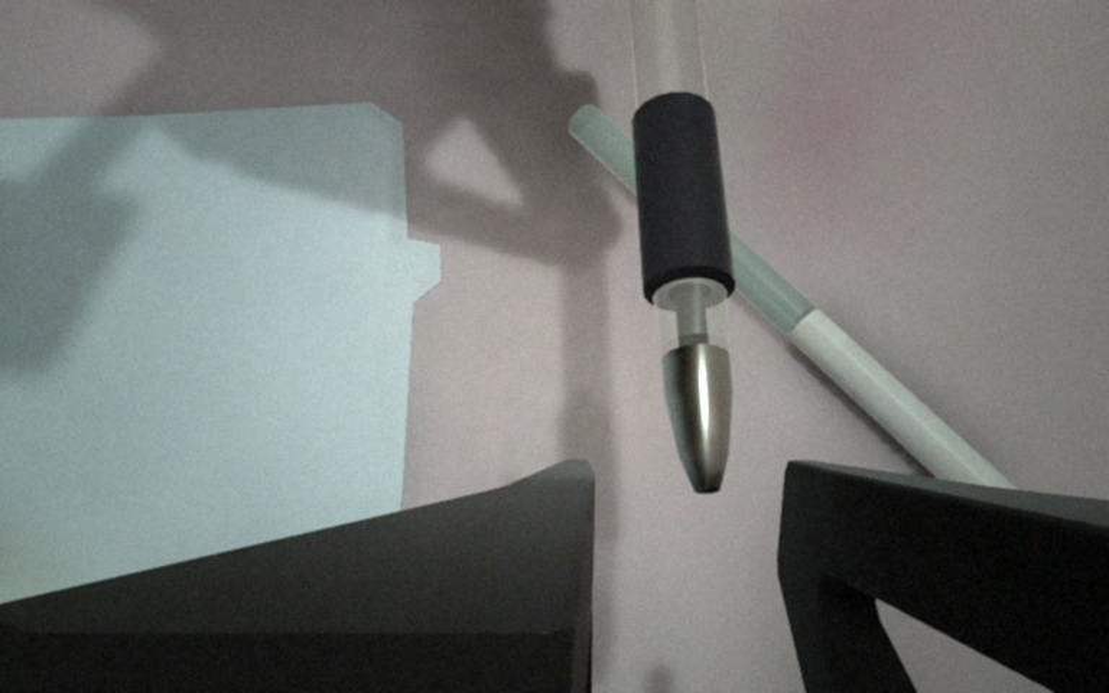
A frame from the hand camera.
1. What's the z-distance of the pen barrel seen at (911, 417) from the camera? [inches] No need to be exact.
Approx. 7 inches.
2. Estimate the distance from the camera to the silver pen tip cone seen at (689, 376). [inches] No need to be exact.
Approx. 4 inches.
